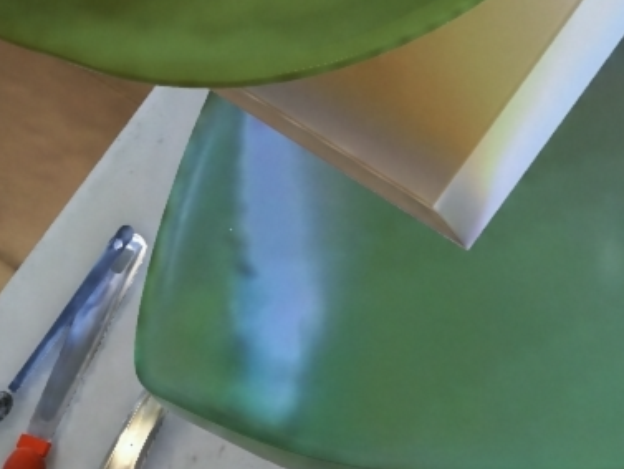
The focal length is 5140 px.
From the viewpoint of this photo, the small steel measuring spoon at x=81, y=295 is 7.4 feet away.
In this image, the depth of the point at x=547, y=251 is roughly 6.4 feet.
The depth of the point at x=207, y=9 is 5.0 feet.
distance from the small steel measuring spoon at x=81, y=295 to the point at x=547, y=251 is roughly 1.2 feet
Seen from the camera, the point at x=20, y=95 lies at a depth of 11.2 feet.
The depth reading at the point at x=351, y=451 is 6.4 feet.
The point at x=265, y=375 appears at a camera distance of 6.4 feet.
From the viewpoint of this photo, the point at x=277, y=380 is 6.4 feet away.
